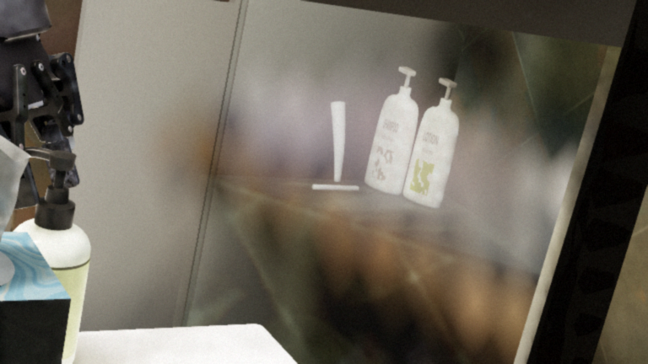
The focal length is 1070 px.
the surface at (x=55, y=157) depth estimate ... 80 cm
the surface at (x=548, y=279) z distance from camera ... 81 cm
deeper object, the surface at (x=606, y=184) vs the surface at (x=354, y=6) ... The surface at (x=606, y=184)
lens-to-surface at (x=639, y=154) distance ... 81 cm
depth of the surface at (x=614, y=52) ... 76 cm
